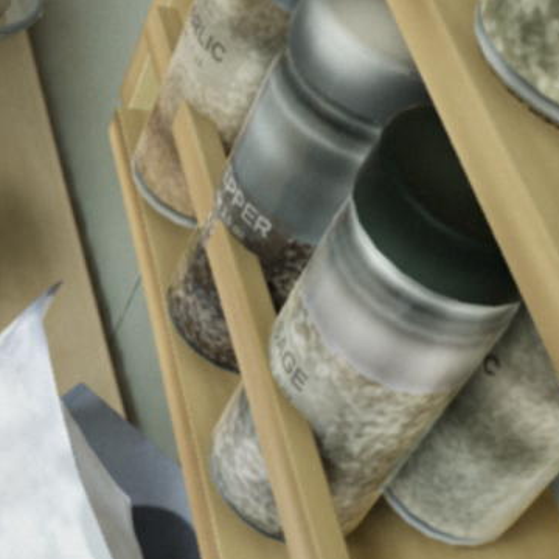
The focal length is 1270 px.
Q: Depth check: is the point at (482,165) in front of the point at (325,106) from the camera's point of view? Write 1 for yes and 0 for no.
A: 1
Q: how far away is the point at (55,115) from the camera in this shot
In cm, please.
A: 70.0 cm
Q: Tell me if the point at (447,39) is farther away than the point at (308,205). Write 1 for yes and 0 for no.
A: 0
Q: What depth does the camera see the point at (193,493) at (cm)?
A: 29.4 cm
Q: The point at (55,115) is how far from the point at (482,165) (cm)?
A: 53.5 cm
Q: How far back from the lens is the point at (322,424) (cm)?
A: 25.6 cm
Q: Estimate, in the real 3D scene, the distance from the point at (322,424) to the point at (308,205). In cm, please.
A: 4.8 cm
